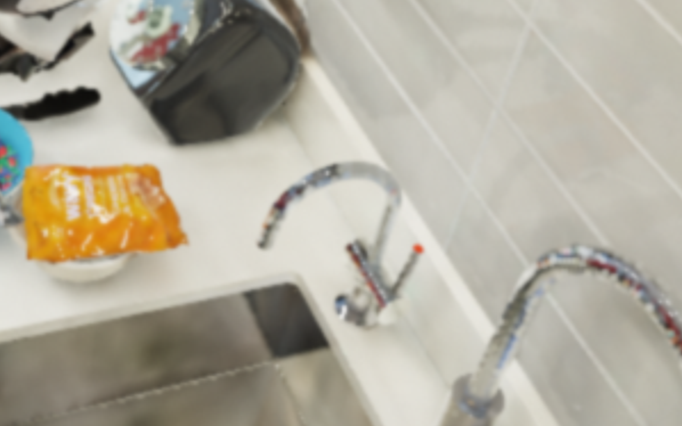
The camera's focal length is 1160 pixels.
The orange packet at pixel 122,197 lies at roughly 1.22 m from the camera.
The depth of the spot at 562,297 is 1.07 m.
Seen from the camera, the small faucet at pixel 379,279 lies at a depth of 1.23 m.
The distance from the camera to the spot at 418,7 is 1.21 m.
